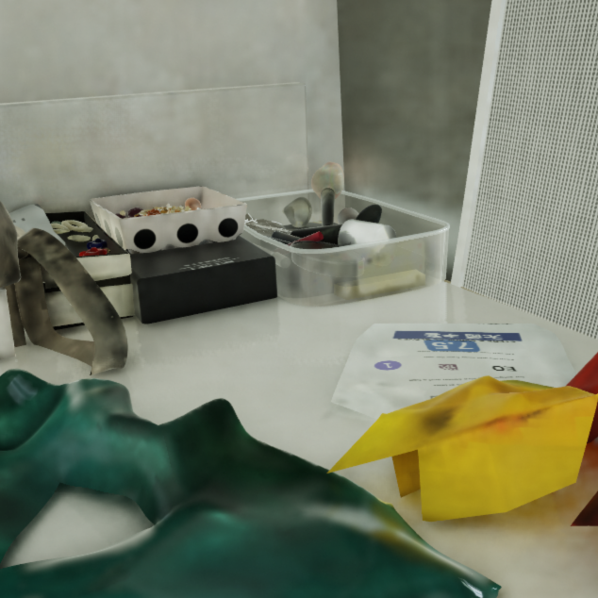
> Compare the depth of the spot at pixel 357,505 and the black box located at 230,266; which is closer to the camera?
The spot at pixel 357,505 is nearer.
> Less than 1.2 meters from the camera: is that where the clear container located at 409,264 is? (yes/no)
Yes
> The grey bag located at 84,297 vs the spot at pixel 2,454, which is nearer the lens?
Should be the spot at pixel 2,454.
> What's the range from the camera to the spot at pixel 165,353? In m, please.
Approximately 0.501 meters.
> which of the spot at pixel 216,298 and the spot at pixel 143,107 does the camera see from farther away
Probably the spot at pixel 143,107.
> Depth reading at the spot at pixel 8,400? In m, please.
Close to 0.388 meters.
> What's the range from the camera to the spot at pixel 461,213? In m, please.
0.595 meters, roughly.
